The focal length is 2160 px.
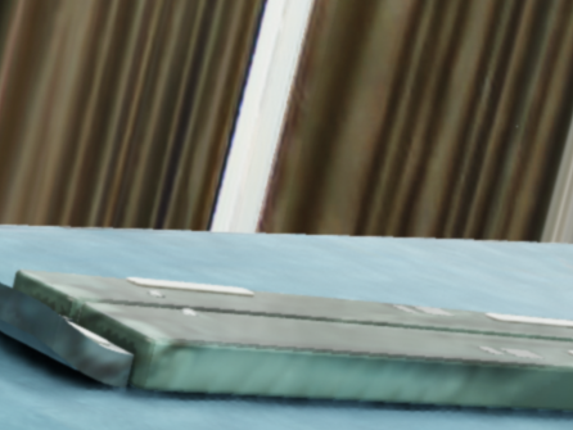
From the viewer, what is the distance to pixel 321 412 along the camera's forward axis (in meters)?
0.595

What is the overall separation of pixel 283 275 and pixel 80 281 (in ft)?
0.623

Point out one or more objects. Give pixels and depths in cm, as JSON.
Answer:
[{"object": "folded stand", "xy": [495, 371], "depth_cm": 64.1}]

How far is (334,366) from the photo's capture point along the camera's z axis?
601 mm

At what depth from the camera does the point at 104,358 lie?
555mm

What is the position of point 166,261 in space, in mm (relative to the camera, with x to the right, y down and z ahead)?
(-42, 16, 758)

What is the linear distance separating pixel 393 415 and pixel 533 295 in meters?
0.281

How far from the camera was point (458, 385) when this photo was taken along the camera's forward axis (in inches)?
24.93

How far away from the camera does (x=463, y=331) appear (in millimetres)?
680

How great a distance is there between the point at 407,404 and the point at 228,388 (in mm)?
73

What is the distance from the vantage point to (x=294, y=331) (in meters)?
0.612

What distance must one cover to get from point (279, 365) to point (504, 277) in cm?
33.7

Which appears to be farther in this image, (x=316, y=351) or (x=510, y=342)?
(x=510, y=342)

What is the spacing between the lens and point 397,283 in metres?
0.833

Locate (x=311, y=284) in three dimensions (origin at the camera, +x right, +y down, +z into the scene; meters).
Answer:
(0.009, 0.025, 0.784)

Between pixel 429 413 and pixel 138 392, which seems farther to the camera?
pixel 429 413

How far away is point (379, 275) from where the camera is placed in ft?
2.756
